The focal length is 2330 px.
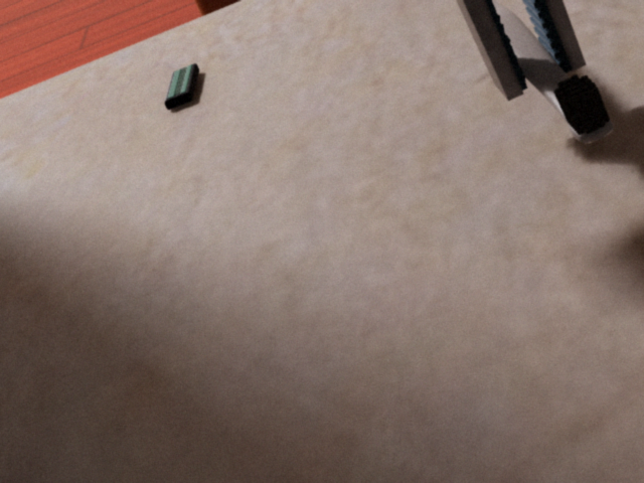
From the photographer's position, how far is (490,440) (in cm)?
65.1

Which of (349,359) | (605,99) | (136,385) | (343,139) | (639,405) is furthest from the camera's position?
(343,139)

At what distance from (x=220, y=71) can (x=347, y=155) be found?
17.8cm

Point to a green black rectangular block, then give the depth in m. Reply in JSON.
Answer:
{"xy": [180, 97], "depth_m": 1.036}

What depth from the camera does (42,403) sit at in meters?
0.81

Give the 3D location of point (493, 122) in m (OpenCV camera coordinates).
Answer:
(0.064, -0.044, 0.865)

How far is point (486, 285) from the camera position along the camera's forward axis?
74.2cm

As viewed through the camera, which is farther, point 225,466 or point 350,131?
point 350,131

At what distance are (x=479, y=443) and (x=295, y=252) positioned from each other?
7.70 inches

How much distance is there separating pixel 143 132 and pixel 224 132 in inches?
2.34

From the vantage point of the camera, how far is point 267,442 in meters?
0.71

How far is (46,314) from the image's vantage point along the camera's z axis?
879mm

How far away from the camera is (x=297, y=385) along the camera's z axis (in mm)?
733

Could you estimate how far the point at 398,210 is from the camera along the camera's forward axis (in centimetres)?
82.7

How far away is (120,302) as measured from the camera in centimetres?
85.9

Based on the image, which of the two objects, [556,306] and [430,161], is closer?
[556,306]

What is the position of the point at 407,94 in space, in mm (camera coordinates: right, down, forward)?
(34, -59, 931)

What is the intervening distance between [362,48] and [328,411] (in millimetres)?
326
